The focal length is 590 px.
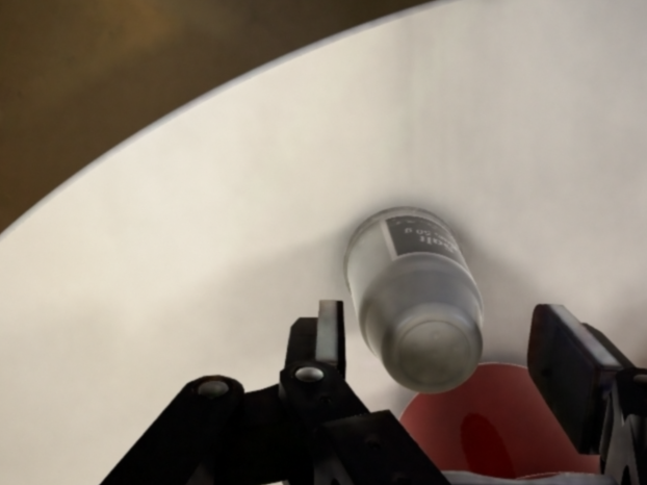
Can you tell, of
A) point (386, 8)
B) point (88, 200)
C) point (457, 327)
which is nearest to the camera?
point (457, 327)

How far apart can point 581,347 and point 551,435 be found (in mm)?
71

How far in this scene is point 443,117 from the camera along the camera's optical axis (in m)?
0.21

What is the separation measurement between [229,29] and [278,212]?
2.464 ft

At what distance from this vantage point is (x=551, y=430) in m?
0.19

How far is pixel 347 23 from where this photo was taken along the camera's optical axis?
0.89 m

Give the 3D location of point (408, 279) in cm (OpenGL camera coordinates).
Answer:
(2.4, -1.1, -16.9)

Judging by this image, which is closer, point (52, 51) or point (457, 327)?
point (457, 327)

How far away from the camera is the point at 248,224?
0.23m

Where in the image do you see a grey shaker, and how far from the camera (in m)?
[421, 308], 0.157 m

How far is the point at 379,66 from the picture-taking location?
206mm

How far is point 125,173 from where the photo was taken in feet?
0.72

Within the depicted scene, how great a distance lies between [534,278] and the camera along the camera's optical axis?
0.23m

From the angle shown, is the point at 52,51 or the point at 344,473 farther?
the point at 52,51

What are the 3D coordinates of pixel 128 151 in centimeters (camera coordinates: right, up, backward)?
(-7.1, 3.3, -21.7)

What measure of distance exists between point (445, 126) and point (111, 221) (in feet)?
0.42

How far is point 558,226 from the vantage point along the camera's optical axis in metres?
0.22

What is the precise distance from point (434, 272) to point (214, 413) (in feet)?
0.28
